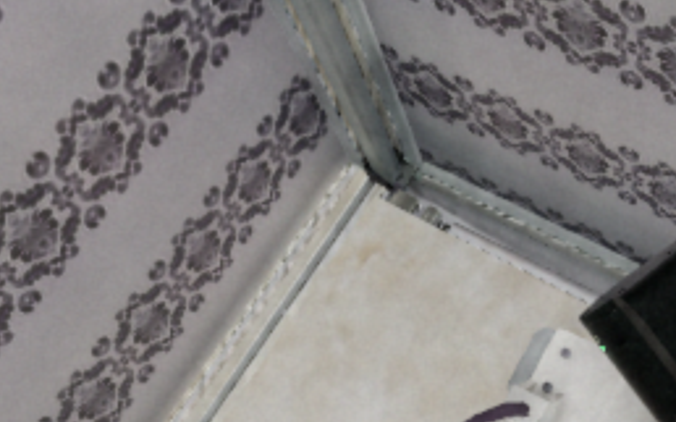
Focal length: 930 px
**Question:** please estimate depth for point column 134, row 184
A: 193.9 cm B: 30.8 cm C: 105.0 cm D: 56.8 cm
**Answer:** D

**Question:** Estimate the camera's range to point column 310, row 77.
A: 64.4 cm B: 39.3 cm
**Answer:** A

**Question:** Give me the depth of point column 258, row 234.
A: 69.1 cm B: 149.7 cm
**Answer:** A

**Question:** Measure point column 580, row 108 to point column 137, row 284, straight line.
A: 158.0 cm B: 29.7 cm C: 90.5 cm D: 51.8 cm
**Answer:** B

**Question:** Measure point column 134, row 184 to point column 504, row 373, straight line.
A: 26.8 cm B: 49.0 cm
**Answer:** A

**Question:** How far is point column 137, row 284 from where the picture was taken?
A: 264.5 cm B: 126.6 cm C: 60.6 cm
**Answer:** C

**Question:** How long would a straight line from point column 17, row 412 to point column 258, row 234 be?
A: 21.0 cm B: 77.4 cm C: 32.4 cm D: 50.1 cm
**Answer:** A

